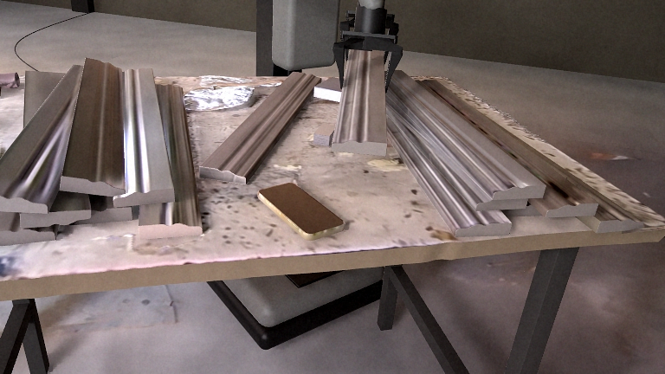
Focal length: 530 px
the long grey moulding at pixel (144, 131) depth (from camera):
33.5 inches
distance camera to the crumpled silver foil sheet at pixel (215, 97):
44.2 inches
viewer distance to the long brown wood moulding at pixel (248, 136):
36.2 inches
